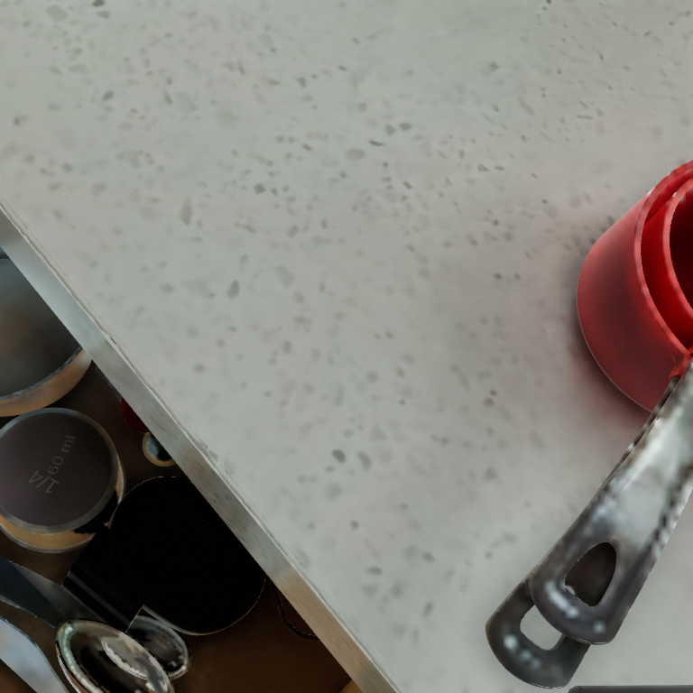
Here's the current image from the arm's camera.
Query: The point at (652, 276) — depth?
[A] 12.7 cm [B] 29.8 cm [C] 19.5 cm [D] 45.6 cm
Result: [C] 19.5 cm
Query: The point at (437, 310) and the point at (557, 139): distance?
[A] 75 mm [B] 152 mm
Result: [A] 75 mm
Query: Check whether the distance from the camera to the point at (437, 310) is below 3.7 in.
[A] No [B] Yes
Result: [A] No
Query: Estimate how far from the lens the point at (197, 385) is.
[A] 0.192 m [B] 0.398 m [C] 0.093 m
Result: [A] 0.192 m
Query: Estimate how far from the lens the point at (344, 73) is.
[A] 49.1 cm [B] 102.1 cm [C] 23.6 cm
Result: [C] 23.6 cm
